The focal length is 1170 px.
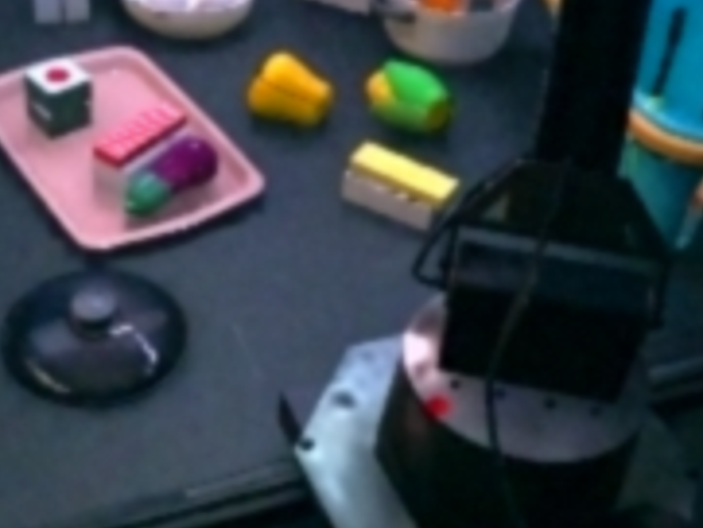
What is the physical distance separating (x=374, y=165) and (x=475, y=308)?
311 mm

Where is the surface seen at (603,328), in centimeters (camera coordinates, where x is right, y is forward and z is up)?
(11.5, 54.2, -2.9)

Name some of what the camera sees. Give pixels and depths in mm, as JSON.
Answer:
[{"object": "purple toy eggplant", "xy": [176, 165], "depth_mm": 816}, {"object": "round white container", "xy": [421, 36], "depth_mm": 987}, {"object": "teal basket", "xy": [662, 168], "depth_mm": 785}, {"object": "black pot lid", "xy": [106, 308], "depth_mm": 709}]

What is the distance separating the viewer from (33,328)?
2.332 feet

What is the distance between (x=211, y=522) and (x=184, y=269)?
21.8 cm

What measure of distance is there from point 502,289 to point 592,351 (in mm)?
54

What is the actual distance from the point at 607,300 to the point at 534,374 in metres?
0.054

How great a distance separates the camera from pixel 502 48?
104.4 cm

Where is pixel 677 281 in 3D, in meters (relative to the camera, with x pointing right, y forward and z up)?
(0.229, 0.836, -0.012)

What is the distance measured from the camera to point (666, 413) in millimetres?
735

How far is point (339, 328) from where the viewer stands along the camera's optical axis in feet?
2.501

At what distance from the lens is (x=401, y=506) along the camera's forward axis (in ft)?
1.986

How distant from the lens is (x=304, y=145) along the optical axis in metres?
0.904

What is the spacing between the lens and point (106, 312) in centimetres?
70.5

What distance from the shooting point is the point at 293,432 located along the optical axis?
655 mm
